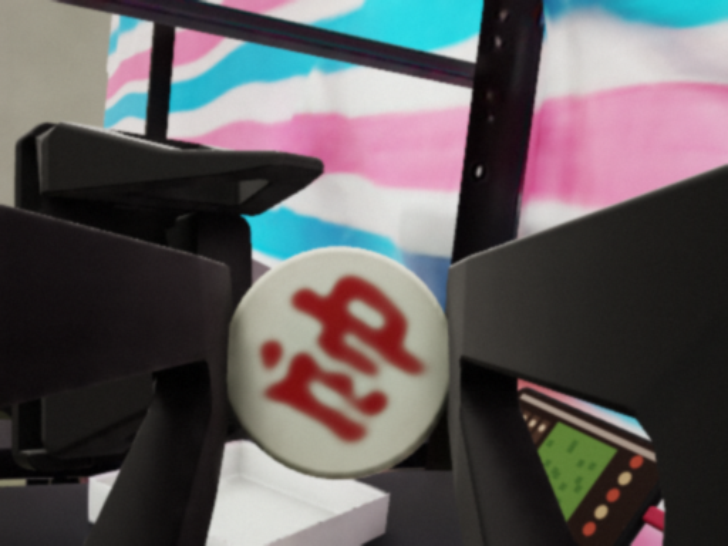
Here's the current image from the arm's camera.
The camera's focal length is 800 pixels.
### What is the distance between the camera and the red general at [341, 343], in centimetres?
approx. 9.0 centimetres

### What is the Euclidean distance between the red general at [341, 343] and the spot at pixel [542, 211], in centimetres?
approx. 51.8 centimetres

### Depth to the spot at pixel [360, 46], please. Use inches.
approx. 21.6 inches

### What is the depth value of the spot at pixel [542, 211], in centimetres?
approx. 58.8 centimetres

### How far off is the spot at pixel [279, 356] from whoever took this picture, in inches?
approx. 3.5 inches

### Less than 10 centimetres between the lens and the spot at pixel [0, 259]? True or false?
true

